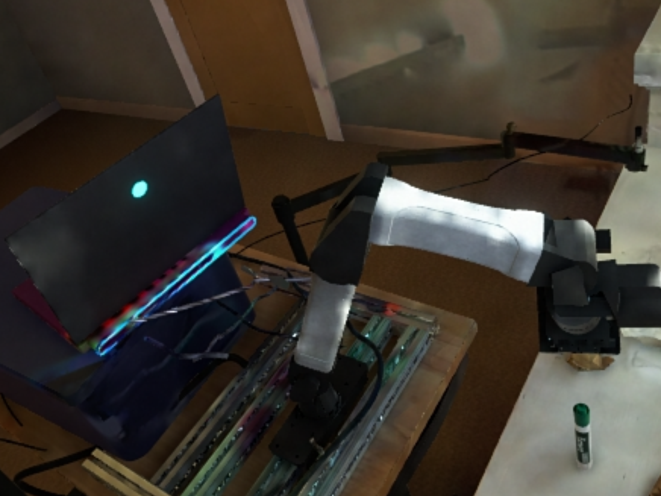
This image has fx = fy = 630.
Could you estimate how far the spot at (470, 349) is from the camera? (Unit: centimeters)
207.2 cm
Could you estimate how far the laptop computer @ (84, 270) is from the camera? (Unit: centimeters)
91.8 cm
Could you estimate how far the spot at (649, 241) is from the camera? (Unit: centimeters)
105.7 cm
